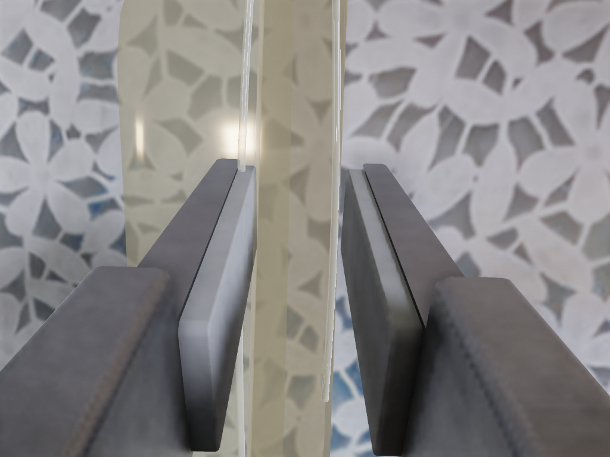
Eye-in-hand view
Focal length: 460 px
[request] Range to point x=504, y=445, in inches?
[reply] approx. 1.0 inches
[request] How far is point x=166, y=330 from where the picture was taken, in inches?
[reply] approx. 1.5 inches
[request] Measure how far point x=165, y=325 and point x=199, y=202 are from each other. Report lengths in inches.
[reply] approx. 1.2 inches
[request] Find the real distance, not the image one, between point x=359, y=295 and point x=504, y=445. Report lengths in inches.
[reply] approx. 1.5 inches
